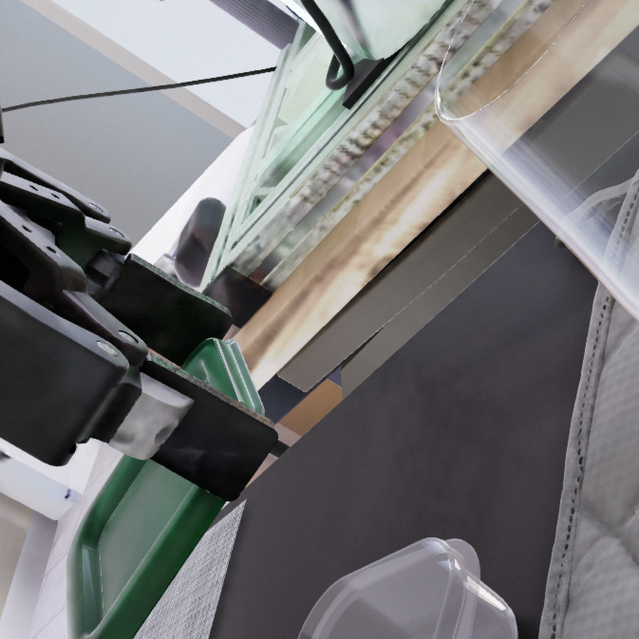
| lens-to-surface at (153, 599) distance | 33 centimeters |
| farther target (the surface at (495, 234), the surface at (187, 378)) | The surface at (495, 234) |
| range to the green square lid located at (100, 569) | 38 centimeters |
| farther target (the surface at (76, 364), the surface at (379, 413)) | The surface at (379, 413) |
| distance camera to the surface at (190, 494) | 33 centimeters |
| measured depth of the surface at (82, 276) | 31 centimeters |
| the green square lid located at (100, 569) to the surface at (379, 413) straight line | 19 centimeters |
